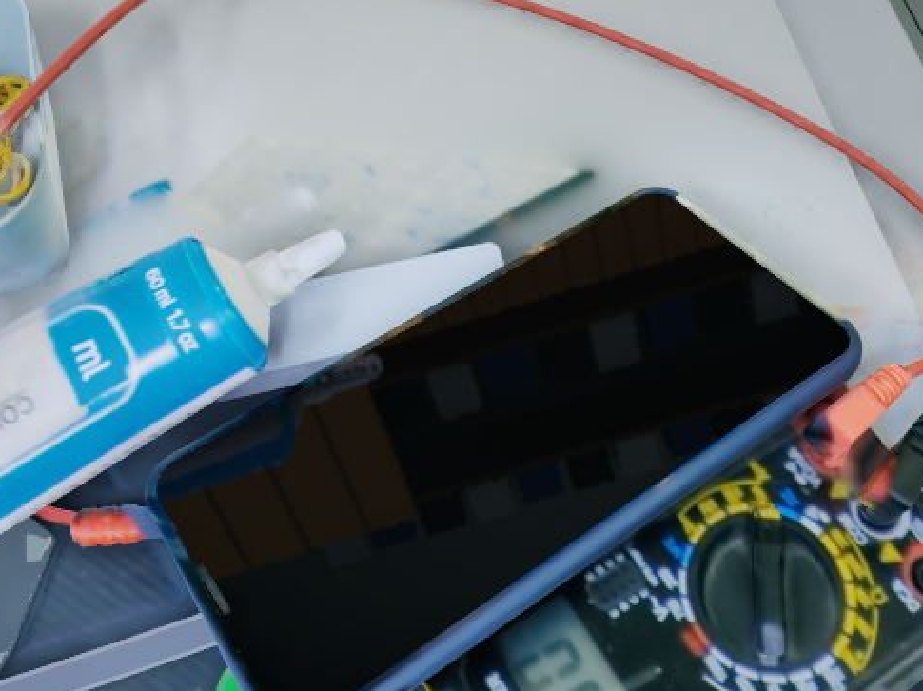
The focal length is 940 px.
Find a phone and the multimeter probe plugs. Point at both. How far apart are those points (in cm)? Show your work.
Phone: at (453, 410), depth ≈ 22.2 cm
Multimeter probe plugs: at (908, 471), depth ≈ 20.4 cm
Offset in the image plane ≈ 10.0 cm
Depth offset = 22.2 − 20.4 = 1.8 cm
Total distance = √(offset in the image plane² + depth offset²) = √(10.0² + 1.8²) = 10.2 cm
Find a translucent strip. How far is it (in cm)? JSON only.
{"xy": [80, 674], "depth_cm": 20.9}
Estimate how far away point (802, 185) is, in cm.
29.3
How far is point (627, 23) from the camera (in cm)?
31.7
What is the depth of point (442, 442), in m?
0.22
